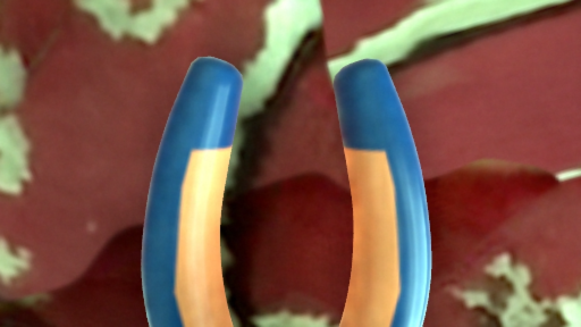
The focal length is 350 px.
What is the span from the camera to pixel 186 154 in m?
0.06

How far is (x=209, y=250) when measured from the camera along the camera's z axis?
0.07 m

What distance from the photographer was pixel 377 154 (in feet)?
0.21

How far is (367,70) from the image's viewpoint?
0.208 ft

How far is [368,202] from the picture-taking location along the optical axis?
0.221 ft

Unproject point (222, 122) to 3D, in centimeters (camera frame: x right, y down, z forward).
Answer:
(-1.2, -0.8, 6.5)

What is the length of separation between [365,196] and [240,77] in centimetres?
3.3

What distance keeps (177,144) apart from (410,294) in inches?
2.03

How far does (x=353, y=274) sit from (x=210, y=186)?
37 mm

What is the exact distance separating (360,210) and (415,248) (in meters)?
0.01

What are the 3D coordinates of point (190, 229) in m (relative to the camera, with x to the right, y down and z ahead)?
(-0.018, 0.012, 0.065)

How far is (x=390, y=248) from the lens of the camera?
0.217ft

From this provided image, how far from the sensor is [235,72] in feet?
0.22

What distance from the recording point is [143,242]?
6.7 centimetres

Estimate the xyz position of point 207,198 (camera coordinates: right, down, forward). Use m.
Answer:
(-0.016, 0.006, 0.066)

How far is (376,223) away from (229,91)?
37 mm

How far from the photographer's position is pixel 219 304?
0.07 meters
